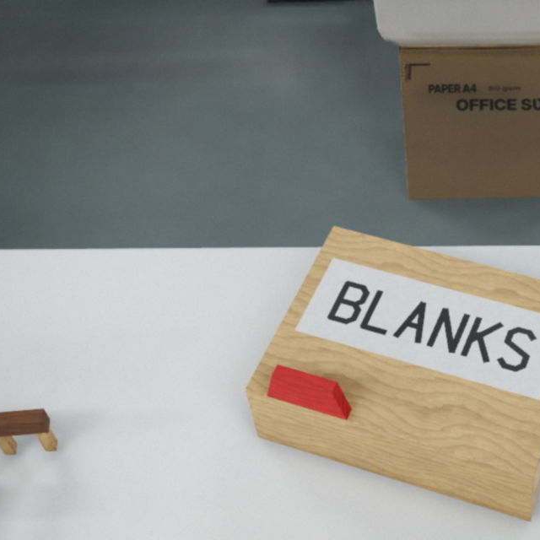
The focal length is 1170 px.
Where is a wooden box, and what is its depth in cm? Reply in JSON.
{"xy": [485, 412], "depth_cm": 57.9}
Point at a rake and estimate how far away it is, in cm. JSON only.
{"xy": [1, 424], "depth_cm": 59.6}
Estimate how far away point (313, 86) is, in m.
2.06
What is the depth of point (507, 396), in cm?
58.4
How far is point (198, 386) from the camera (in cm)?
65.1
